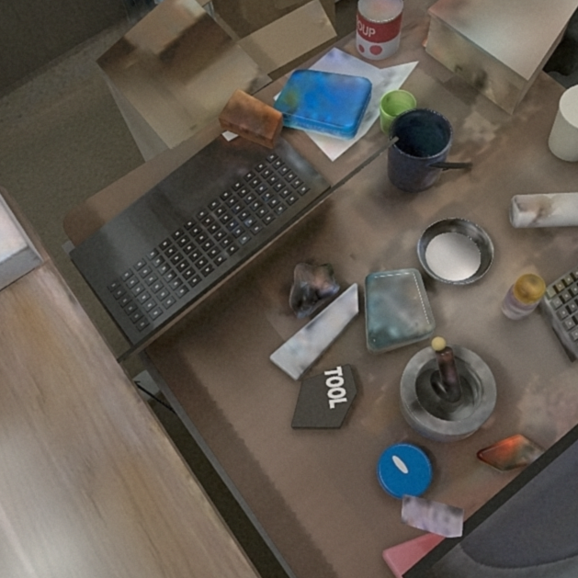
If I'm looking through this camera, how far away is the pale teal container at 401,308 in cm?
=> Roughly 74 centimeters from the viewpoint.
Kindly provide the distance between the round dish at 466,262 and the dark blue mug at 415,141. Report lengths in cm.
=> Roughly 19 centimeters.
Is it more than 54 centimeters from the camera to the orange-brown block at 241,116?
=> Yep.
Which is farther from the spot the photo was taken from, point 105,22 or the dark blue mug at 415,141?
=> Probably point 105,22.
